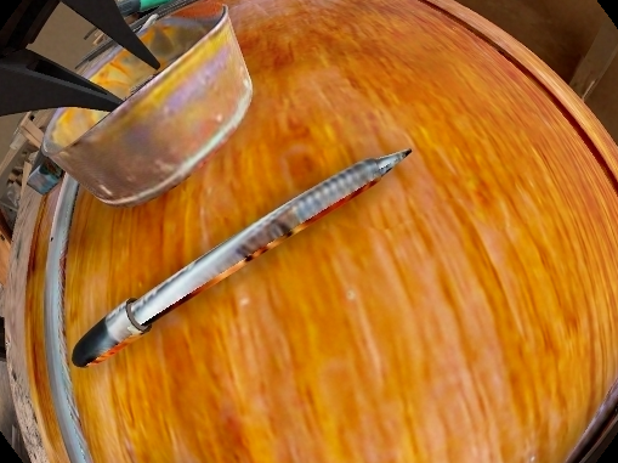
> How far away from the viewer does the point at x=351, y=136 sit? Reply in plain English.
The camera is separated from the point at x=351, y=136 by 9.5 cm.
> How far away does the slender pointed rod at pixel x=244, y=243 sit from the point where this was shot? Reply in plain English.
The range from the camera to the slender pointed rod at pixel x=244, y=243 is 7.2 cm.
> the depth at the grey metal strip at pixel x=60, y=235? Reply in plain English.
The grey metal strip at pixel x=60, y=235 has a depth from the camera of 9.3 cm.
> So how far away from us is the rusty nail can at pixel x=157, y=156 in this picture? Reply in plain English.
Looking through the camera, the rusty nail can at pixel x=157, y=156 is about 8.1 cm away.
> depth of the point at x=318, y=216
Reply in plain English.
Measured from the camera, the point at x=318, y=216 is 7.7 cm away.
> How far does the camera sit from the point at x=152, y=255? Reply in plain English.
From where the picture was taken, the point at x=152, y=255 is about 8.6 cm away.
> Assess if the point at x=245, y=445 is at a larger distance from the camera than the point at x=214, y=232.
no
> Depth of the point at x=300, y=37 from the viewer? Reply in plain English.
From the viewpoint of this photo, the point at x=300, y=37 is 13.6 cm away.
